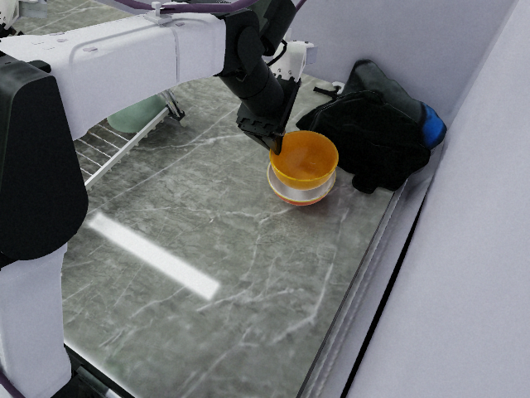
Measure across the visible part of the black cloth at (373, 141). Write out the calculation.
Physical size ~ 21.6 cm
Opposite edges: (333, 99), (407, 178)
Apparent size = sqrt((407 - 333)**2 + (178 - 99)**2) = 108 px
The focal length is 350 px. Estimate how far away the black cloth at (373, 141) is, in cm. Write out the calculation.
Depth = focal length * physical size / apparent size = 350 * 21.6 / 108 = 70.0 cm
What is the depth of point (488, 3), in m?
0.530
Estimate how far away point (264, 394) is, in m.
0.482
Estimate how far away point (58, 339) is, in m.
0.336
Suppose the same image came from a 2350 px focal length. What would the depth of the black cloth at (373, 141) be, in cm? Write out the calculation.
Depth = focal length * physical size / apparent size = 2350 * 21.6 / 108 = 470.0 cm
